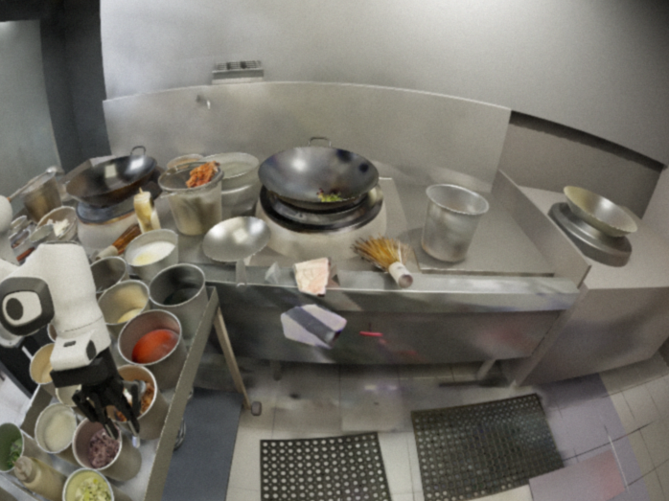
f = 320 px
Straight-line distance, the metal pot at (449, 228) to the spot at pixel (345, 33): 1037 mm.
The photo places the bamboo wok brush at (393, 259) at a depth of 938 mm.
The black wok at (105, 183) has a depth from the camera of 1226 mm.
